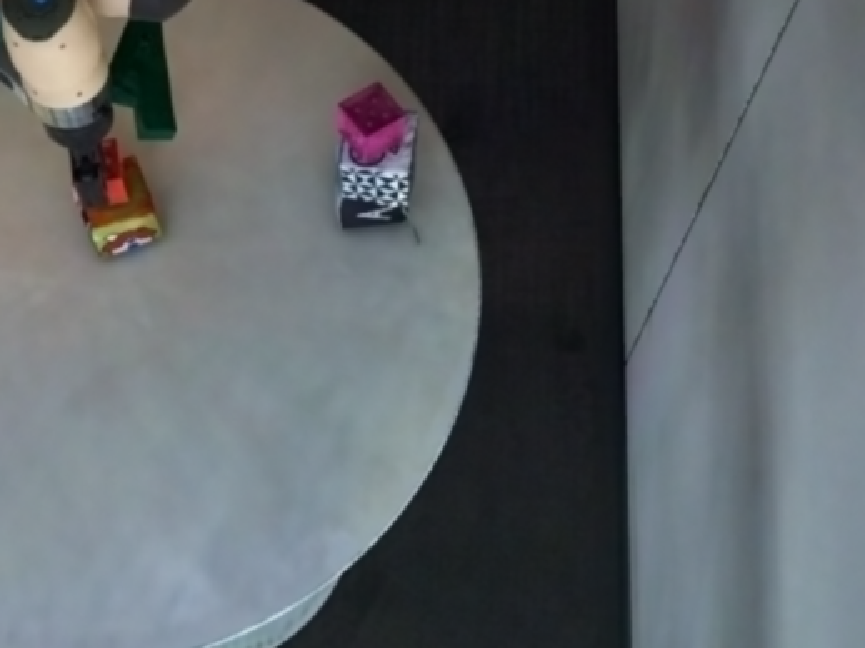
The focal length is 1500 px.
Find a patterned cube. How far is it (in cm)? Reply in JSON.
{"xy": [380, 179], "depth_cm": 167.0}
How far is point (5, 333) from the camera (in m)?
1.759
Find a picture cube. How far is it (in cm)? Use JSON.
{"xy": [112, 230], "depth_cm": 173.0}
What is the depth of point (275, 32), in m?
1.901
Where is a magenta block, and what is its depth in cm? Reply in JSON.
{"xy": [367, 137], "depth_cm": 160.8}
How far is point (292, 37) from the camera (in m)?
1.898
